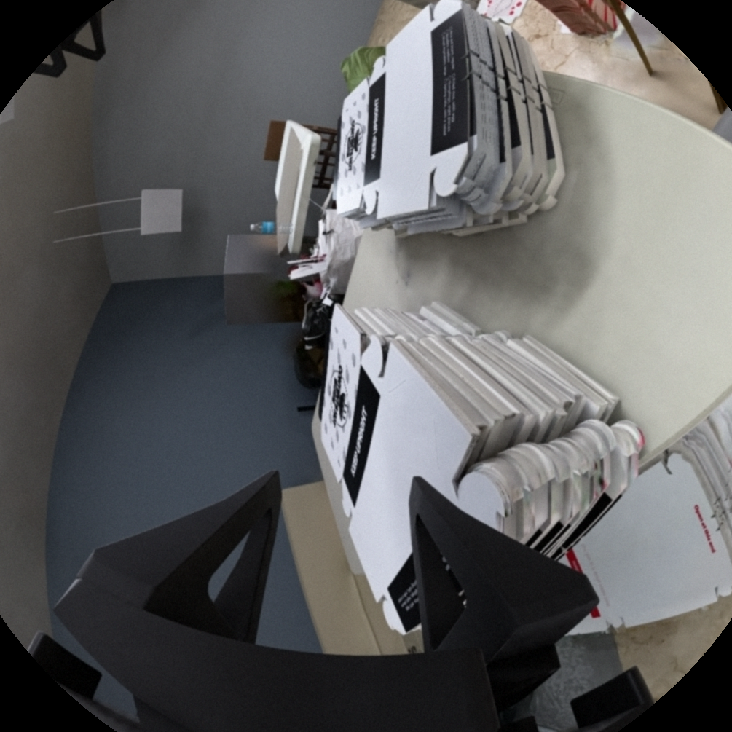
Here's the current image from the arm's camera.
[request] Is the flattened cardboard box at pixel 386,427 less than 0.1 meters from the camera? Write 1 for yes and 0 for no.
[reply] 0
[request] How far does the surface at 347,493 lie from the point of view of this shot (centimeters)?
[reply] Close to 34.7 centimeters.
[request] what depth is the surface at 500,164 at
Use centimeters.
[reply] About 19.3 centimeters.
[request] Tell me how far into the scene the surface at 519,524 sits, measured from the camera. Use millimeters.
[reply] 129 millimeters or so.
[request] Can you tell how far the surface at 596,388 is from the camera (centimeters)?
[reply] 18.5 centimeters.
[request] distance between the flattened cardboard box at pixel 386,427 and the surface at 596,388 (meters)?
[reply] Estimated: 0.169 meters.
